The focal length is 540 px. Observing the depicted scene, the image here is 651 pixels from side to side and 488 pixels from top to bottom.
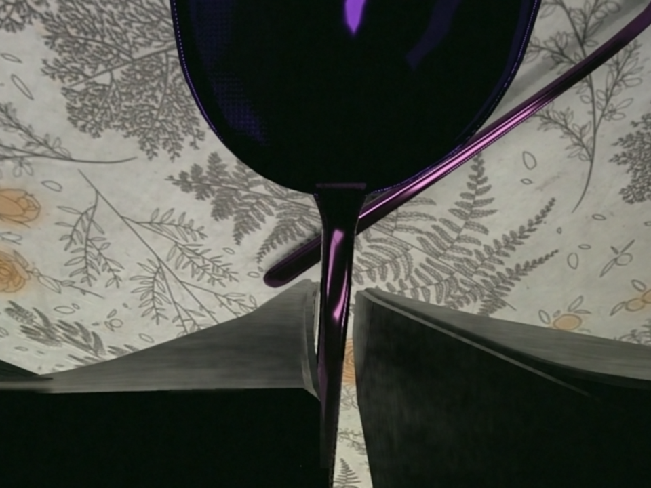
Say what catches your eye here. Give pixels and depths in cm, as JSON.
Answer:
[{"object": "dark purple fork", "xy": [522, 112], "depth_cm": 17.6}]

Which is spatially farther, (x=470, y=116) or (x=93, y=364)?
(x=470, y=116)

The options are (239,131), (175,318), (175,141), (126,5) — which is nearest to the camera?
(239,131)

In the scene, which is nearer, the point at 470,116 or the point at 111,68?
the point at 470,116

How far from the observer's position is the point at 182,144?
18.9 cm

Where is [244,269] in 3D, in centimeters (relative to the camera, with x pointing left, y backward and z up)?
(3.5, -23.1, -1.1)

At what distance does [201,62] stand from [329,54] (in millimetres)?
16

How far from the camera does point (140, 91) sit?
17.5 centimetres

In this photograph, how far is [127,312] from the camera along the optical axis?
245 millimetres

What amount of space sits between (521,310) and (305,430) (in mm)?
197

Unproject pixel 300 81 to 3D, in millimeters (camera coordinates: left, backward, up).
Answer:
(3, -67, 20)

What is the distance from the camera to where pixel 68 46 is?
0.536 feet

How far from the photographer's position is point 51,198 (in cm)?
20.1

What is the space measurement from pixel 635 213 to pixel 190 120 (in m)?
0.174

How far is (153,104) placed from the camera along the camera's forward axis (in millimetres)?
178

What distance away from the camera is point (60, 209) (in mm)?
204

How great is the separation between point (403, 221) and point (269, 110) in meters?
0.156

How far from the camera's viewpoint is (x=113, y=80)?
17.2 cm
